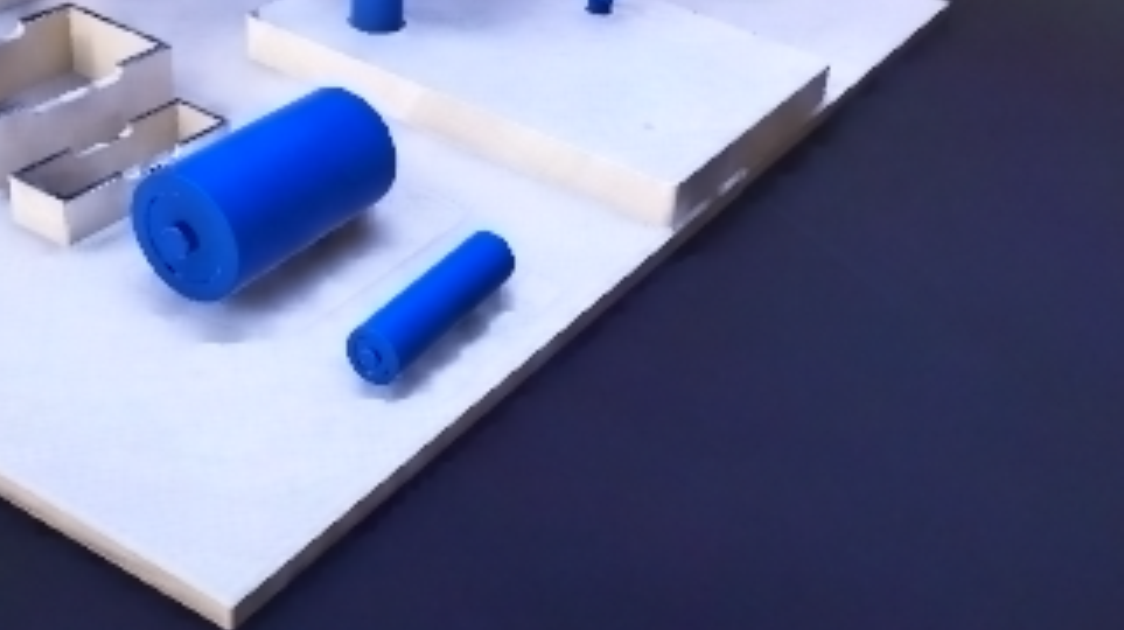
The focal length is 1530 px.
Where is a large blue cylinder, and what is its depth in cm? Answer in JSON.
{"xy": [208, 250], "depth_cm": 34.6}
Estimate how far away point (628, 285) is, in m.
0.394
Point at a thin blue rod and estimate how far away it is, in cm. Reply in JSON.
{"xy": [376, 351], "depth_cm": 33.4}
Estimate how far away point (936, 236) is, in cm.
44.1
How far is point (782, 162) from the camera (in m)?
0.467
